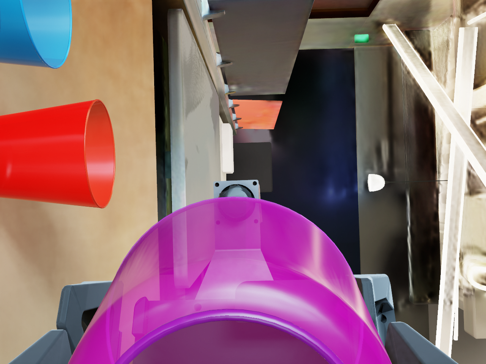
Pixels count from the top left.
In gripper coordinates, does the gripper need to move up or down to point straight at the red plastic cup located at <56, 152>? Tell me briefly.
Move down.
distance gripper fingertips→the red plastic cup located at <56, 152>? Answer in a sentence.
The red plastic cup located at <56, 152> sits 27.9 cm from the gripper's fingertips.
